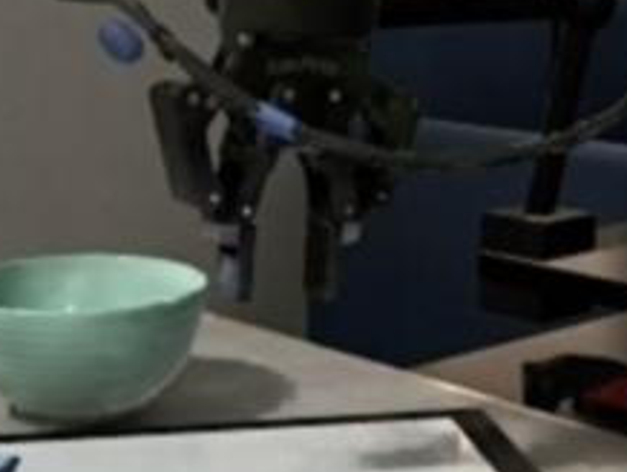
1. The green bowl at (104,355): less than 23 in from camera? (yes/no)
No
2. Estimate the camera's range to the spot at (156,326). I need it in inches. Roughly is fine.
36 in
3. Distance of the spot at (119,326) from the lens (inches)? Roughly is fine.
35 in
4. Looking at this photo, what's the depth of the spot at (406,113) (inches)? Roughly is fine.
31 in
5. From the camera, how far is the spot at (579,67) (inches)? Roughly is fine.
58 in
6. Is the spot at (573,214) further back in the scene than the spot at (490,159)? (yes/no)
Yes
